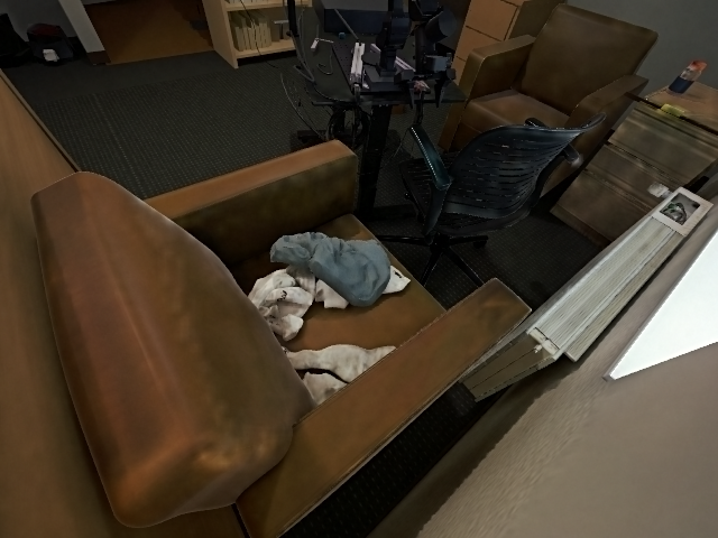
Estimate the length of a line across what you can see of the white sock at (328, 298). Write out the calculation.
Real size ≈ 9.5 cm
Endpoints: (315, 288), (340, 308)
Size in pixels = √((340 − 315)² + (308 − 288)²) = 32 px
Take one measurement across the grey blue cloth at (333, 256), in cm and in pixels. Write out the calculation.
Real size ≈ 31.4 cm
Endpoints: (293, 235), (386, 284)
Size in pixels = √((386 − 293)² + (284 − 235)²) = 105 px
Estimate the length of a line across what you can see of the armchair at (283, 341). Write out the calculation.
Real size ≈ 80.0 cm
Endpoints: (62, 369), (531, 311)
Size in pixels = √((531 − 62)² + (369 − 311)²) = 473 px
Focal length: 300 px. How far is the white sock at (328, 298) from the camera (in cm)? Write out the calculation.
Depth = focal length × real size ÷ size in pixels = 300 × 9.5 ÷ 32 = 89.1 cm
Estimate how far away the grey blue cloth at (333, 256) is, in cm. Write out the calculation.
Depth = focal length × real size ÷ size in pixels = 300 × 31.4 ÷ 105 = 89.7 cm
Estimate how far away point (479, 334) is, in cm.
62.5
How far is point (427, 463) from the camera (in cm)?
106.4
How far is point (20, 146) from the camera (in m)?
0.74
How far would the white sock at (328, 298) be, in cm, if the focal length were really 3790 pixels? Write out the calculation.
Depth = focal length × real size ÷ size in pixels = 3790 × 9.5 ÷ 32 = 1125.2 cm
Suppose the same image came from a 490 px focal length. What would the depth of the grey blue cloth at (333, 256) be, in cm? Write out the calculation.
Depth = focal length × real size ÷ size in pixels = 490 × 31.4 ÷ 105 = 146.5 cm
